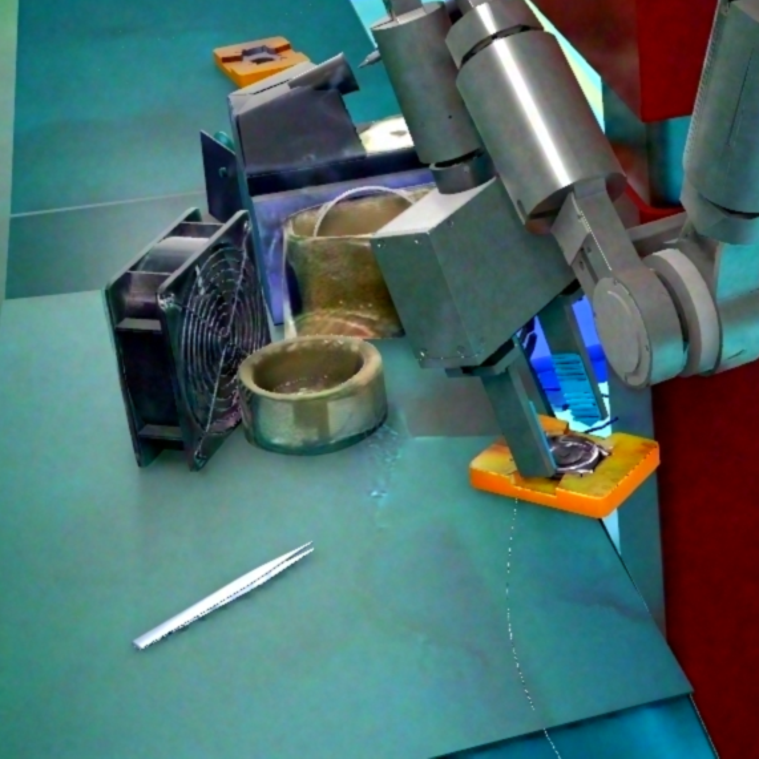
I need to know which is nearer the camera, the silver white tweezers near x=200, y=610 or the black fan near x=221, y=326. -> silver white tweezers
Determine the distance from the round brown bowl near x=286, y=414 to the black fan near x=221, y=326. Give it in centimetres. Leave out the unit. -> 7.7
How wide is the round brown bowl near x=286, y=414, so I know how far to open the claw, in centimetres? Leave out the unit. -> 9.2
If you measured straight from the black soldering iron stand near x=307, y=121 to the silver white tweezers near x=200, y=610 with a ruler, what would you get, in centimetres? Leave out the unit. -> 42.7
